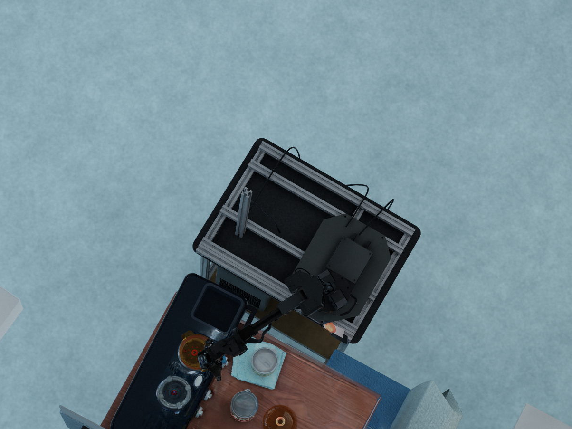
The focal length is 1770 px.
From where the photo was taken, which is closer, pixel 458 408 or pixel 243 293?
pixel 458 408

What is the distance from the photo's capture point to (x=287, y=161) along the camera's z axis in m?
4.61

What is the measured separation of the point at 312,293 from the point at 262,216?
1.684 feet

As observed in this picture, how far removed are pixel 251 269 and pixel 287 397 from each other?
342 mm

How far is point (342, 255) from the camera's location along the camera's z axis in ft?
14.78

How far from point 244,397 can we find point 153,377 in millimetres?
238

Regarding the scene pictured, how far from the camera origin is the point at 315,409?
4.51 m

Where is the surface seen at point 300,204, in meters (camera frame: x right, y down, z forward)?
(0.037, -0.027, 4.623)

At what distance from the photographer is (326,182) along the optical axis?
4.61 m

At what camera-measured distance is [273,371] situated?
450.4cm

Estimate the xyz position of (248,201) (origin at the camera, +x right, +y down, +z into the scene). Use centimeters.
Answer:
(-8.9, -3.2, 422.3)

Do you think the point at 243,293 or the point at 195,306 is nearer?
the point at 195,306

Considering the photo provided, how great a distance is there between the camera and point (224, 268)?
454.6 centimetres

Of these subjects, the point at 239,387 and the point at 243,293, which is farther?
the point at 243,293

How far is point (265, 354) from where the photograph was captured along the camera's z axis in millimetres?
4480

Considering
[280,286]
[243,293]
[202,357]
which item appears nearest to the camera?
[202,357]

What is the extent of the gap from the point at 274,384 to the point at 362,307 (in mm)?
297

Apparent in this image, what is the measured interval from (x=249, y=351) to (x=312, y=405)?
213 millimetres

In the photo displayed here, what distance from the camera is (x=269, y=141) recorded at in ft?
15.28

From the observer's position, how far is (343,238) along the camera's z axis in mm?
4514

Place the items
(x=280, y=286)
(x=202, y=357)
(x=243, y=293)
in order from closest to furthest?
(x=202, y=357) < (x=280, y=286) < (x=243, y=293)

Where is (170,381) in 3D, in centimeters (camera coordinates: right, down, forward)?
(-29.1, 42.1, 445.3)

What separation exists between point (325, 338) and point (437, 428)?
73.8 centimetres
